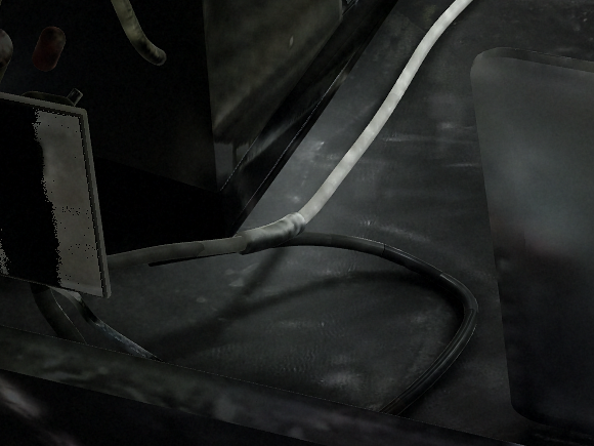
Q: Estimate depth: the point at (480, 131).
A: 84.2cm
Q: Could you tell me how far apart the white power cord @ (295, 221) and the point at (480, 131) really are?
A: 28.5cm
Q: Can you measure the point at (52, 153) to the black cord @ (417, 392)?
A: 28.3cm
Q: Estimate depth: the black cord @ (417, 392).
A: 110.3cm
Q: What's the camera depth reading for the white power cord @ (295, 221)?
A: 111.4cm
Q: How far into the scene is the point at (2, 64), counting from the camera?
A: 90.0cm
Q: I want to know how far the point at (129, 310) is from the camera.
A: 116.6cm
